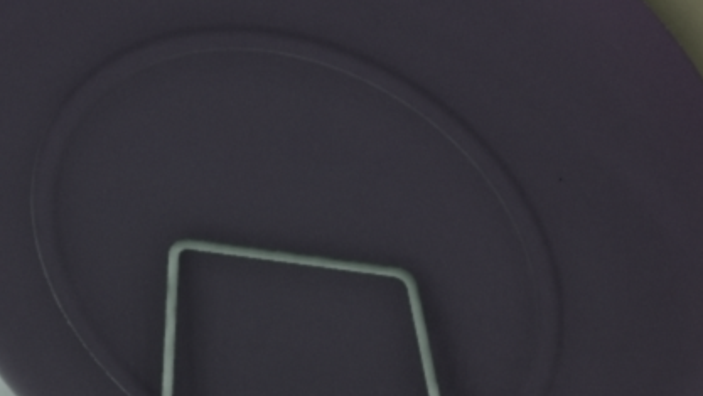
[request] How far are the surface at (91, 253) and the surface at (198, 312) from each other, in m? Return JSON.
[reply] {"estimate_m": 0.03}
[request] So how far is the surface at (12, 145) from the surface at (48, 248), in m? Return JSON.
[reply] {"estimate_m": 0.03}
[request] I'd like the distance from the camera to the surface at (198, 312). In m, please. Return JSON.
[reply] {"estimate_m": 1.35}
[request] What is the depth value of the surface at (418, 379), in m? Return JSON.
[reply] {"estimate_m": 1.34}
[request] Estimate the distance from the camera to the surface at (137, 135). In m, please. Return JSON.
[reply] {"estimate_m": 1.33}
[request] I want to know how far the surface at (12, 145) is from the camera. In m, please. Return JSON.
[reply] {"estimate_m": 1.35}
[request] What's the range from the camera to the surface at (91, 253), in m? Return JSON.
[reply] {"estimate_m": 1.36}
[request] How far back from the lens is the surface at (48, 248), in m? Return JSON.
[reply] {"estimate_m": 1.36}
